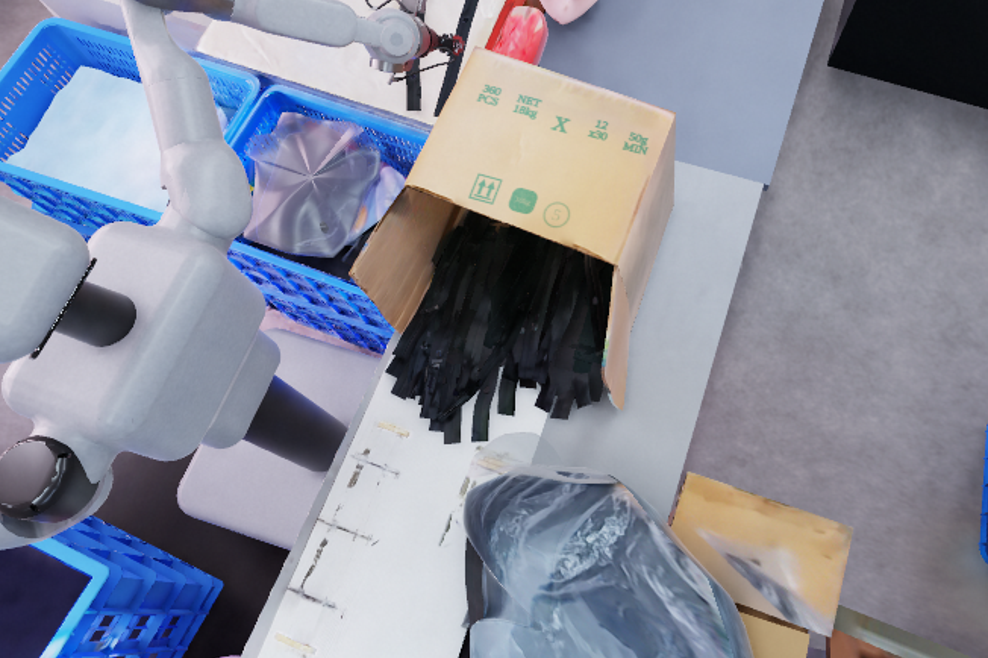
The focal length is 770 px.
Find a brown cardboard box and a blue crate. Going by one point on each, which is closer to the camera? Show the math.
Brown cardboard box: at (531, 149), depth: about 125.7 cm
Blue crate: at (376, 335), depth: about 200.7 cm
Compare the depths: 125.7 < 200.7
Closer to the camera: brown cardboard box
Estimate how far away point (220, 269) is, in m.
1.08
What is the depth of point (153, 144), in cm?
192.7
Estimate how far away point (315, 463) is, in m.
1.74
